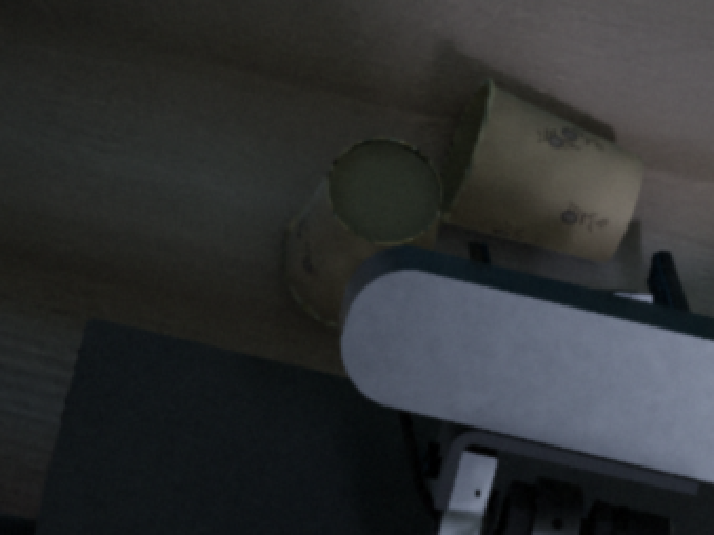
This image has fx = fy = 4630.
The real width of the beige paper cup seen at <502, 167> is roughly 0.2 ft.
